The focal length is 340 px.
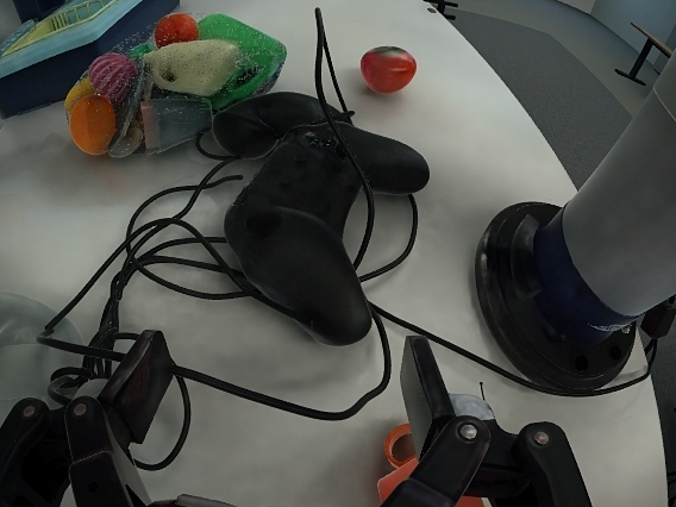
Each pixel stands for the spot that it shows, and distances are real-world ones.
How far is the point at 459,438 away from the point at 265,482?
0.137 meters

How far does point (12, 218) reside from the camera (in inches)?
9.00

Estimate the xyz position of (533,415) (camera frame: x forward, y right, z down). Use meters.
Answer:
(0.177, 0.128, 0.105)

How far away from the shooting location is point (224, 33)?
0.273 meters

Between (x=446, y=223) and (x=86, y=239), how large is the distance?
0.291m

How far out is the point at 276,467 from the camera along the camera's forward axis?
0.157 metres

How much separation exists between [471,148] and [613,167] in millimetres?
183

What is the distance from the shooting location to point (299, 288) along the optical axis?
172 millimetres

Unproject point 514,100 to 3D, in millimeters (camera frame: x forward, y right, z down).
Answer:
(368, 231, -198)

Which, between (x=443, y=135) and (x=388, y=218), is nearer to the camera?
(x=388, y=218)

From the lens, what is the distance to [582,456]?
160 mm

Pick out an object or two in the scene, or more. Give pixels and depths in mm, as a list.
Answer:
- toy dish rack (36, 36): 289 mm
- black game controller (314, 198): 198 mm
- red toy tomato (387, 67): 300 mm

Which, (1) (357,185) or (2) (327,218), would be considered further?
(1) (357,185)

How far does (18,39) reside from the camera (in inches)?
10.41

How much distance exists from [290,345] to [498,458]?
0.147 metres

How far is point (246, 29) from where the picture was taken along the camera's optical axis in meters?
0.268

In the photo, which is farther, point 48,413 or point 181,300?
point 181,300

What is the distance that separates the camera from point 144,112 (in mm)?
230
